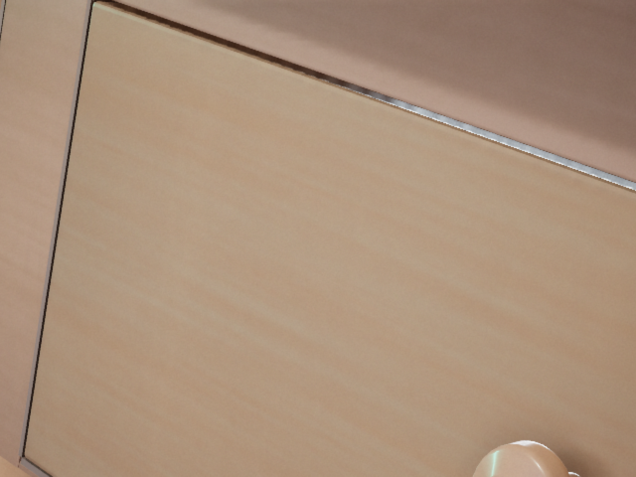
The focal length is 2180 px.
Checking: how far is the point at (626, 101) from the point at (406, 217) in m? 0.092 meters.
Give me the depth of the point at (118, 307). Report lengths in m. 0.756 meters.
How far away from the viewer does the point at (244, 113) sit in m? 0.699 meters.
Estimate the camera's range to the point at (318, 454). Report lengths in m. 0.668 meters.
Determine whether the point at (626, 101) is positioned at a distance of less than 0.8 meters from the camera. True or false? True.
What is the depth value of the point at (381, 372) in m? 0.645 meters.
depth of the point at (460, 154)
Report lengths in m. 0.618 meters.
